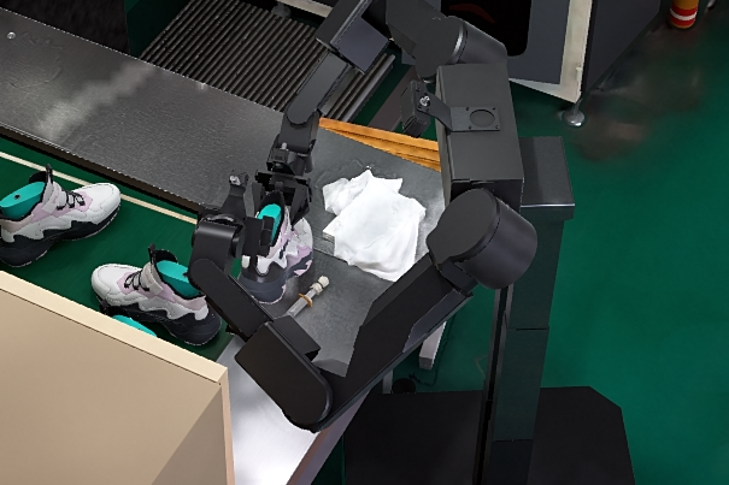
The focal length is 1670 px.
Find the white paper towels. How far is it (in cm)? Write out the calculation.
Pixel: (389, 230)
Edges: (339, 216), (417, 235)
Apparent span = sqrt((417 - 339)^2 + (235 - 216)^2) = 80 px
Actual span: about 15.6 cm
Depth = focal length * actual span / apparent span = 1670 * 15.6 / 80 = 325.6 cm
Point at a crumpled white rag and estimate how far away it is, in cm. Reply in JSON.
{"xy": [341, 195], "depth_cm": 324.7}
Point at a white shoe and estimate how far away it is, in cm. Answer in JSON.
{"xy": [42, 212], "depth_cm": 310.9}
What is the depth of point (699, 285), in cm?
421.2
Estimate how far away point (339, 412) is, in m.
2.552
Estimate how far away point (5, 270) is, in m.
3.147
